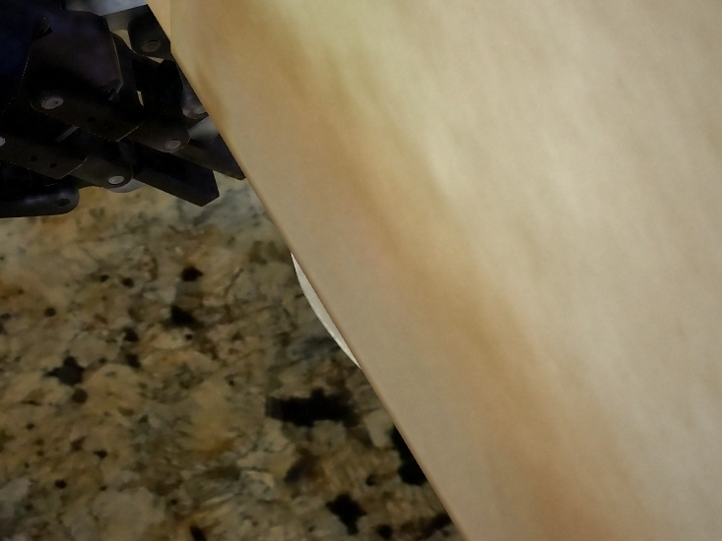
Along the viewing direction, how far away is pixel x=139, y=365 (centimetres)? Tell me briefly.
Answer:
Maybe 113.5 centimeters.
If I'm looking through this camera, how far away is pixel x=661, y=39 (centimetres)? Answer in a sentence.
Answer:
That's 40.5 centimeters.
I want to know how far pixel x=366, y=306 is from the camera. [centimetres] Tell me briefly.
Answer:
58.1 centimeters from the camera.
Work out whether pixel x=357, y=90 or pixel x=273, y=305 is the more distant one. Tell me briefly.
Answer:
Probably pixel x=273, y=305.
